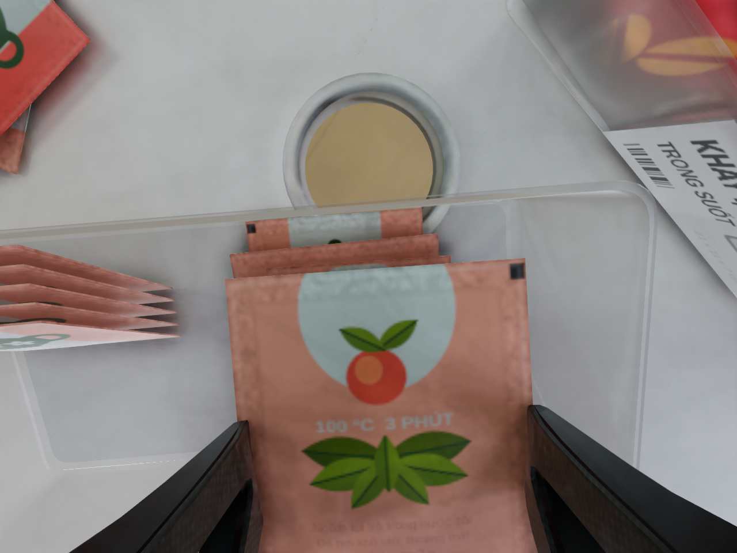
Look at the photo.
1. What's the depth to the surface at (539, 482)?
3.6 inches.
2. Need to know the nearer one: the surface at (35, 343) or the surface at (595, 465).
The surface at (595, 465).
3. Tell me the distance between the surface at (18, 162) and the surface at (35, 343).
2.9 inches.
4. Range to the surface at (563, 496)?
2.9 inches.
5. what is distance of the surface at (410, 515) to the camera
3.8 inches.
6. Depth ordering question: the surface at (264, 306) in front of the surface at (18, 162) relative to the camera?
Yes.
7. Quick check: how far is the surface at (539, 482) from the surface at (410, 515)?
1.1 inches.
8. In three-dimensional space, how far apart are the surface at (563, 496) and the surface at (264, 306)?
2.6 inches.
